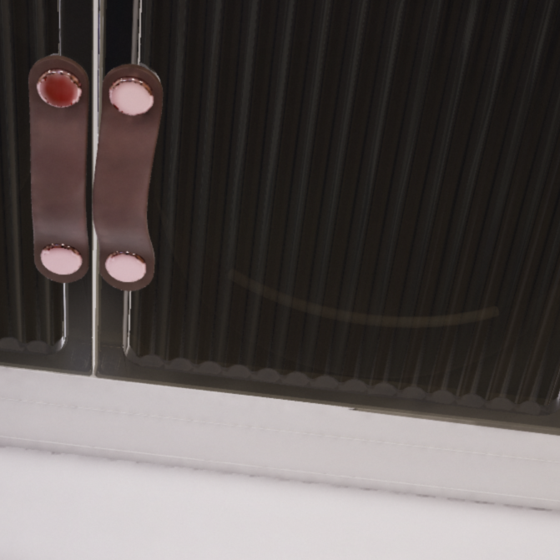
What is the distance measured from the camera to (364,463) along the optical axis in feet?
2.03

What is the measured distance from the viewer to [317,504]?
621 mm

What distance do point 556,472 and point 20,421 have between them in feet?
0.72

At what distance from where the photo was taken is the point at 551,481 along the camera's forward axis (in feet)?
2.02

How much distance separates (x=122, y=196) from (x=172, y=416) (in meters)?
0.12

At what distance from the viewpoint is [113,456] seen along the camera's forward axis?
62.6 cm

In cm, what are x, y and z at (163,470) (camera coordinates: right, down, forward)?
(-4.8, 7.9, 62.7)

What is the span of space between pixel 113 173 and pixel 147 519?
163 mm

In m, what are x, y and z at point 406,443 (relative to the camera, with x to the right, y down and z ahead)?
(0.051, 0.066, 0.608)

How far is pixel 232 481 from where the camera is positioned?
626 millimetres

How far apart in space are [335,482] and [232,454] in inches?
1.77

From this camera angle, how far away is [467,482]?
24.47 inches

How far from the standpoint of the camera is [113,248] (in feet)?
1.79

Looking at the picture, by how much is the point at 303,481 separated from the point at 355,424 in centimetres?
4.2

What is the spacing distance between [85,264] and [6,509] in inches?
4.59

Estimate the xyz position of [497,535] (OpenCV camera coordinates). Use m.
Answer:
(0.089, 0.104, 0.618)

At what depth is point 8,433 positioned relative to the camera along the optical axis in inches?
24.50

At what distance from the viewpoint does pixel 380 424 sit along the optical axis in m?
0.60
